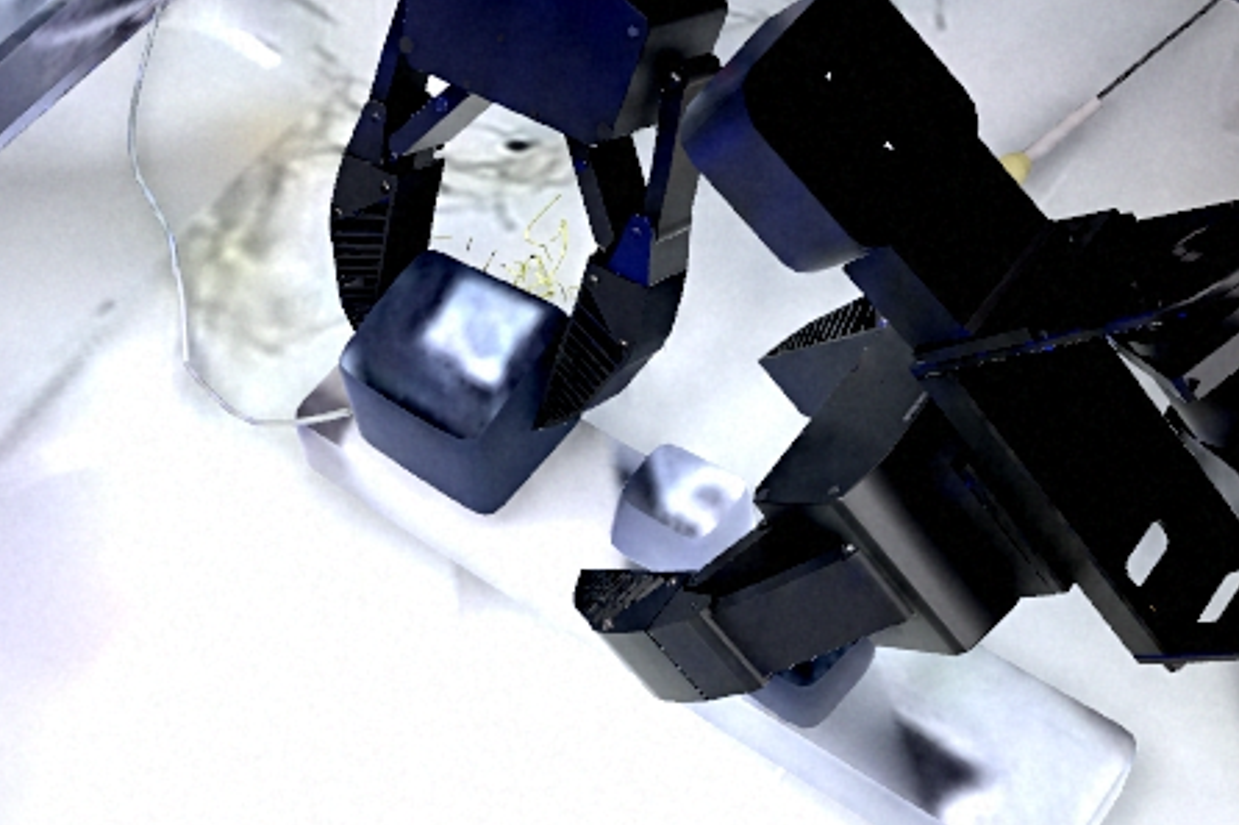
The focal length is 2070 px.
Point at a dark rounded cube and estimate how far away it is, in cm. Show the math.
Pixel: (476, 362)
Edges: (370, 313), (562, 441)
Size in the image = √((562 - 370)² + (441 - 313)²) = 231 px
Actual size ≈ 7.7 cm
Depth = focal length × actual size / size in the image = 2070 × 7.7 / 231 = 69.0 cm
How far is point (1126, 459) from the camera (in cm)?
49.1
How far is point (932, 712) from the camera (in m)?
0.631
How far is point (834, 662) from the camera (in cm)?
60.6
